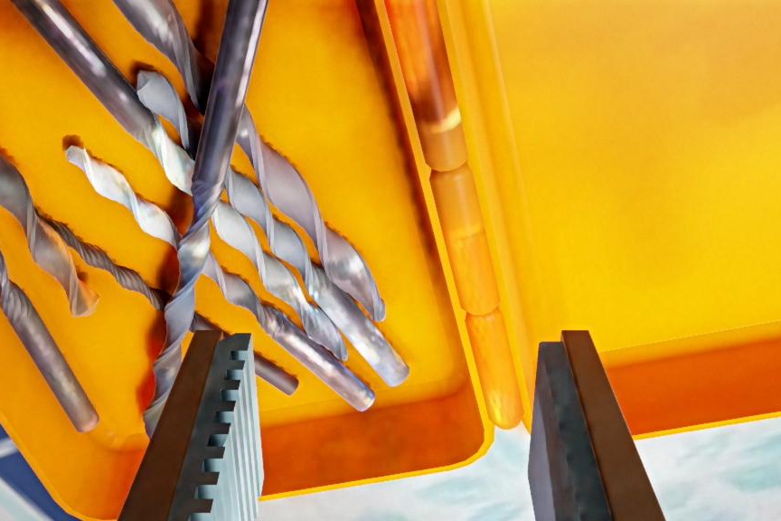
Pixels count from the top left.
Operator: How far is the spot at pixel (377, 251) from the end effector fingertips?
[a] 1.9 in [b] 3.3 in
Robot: b
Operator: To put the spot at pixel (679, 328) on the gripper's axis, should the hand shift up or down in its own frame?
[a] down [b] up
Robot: a
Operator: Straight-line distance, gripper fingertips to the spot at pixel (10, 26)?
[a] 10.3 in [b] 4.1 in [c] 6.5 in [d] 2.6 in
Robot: b
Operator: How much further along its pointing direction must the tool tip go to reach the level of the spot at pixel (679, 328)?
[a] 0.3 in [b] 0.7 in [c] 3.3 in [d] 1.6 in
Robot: c
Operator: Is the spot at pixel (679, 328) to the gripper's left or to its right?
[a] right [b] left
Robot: a
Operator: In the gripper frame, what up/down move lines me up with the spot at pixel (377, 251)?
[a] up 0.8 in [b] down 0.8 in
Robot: b
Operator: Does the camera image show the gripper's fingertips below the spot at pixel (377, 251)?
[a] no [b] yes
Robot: b
